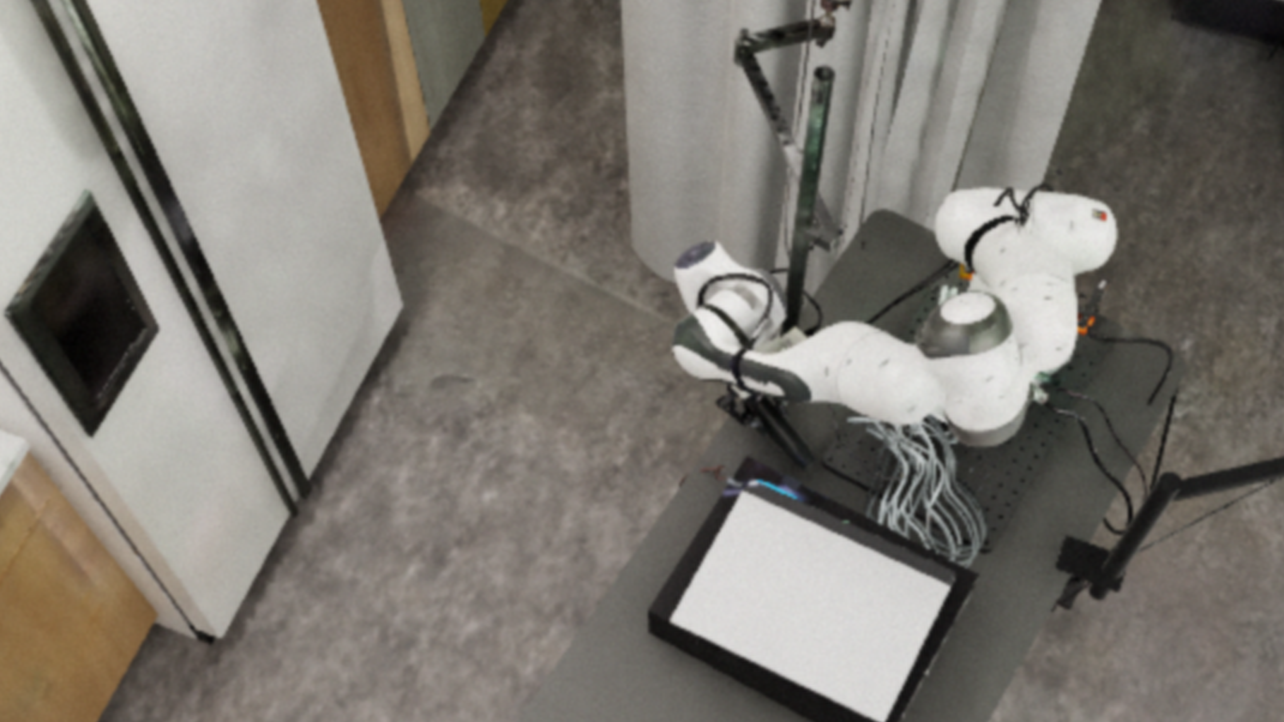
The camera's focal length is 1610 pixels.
Input: is the laptop seen at (865, 596) thinner than 0.66 metres across
[A] Yes [B] No
Output: [A]
